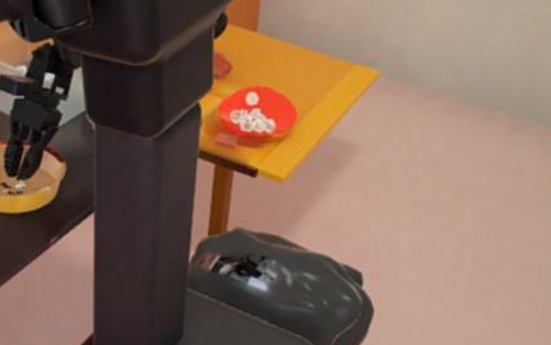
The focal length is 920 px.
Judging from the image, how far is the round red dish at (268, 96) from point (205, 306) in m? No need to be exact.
0.8
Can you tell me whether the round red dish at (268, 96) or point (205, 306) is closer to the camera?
point (205, 306)
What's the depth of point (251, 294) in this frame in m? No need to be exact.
2.2
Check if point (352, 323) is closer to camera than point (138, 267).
No.
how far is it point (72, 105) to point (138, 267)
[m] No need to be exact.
0.5
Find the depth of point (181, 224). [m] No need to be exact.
1.8
